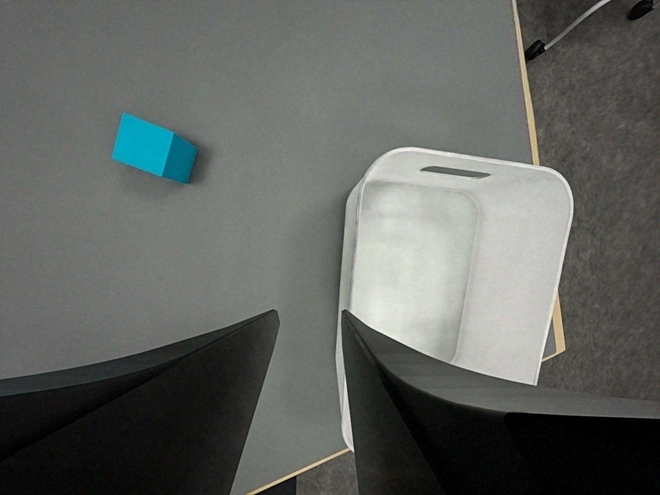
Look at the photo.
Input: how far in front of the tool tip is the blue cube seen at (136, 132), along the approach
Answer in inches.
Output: 4.9 in
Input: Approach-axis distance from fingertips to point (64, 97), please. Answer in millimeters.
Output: 168 mm
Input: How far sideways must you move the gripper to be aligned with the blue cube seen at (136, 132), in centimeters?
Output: 15.3 cm to the left
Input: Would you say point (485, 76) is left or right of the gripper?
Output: right
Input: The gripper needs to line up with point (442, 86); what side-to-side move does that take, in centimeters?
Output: 14.6 cm to the right
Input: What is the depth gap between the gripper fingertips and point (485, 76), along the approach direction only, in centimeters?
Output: 25.1 cm
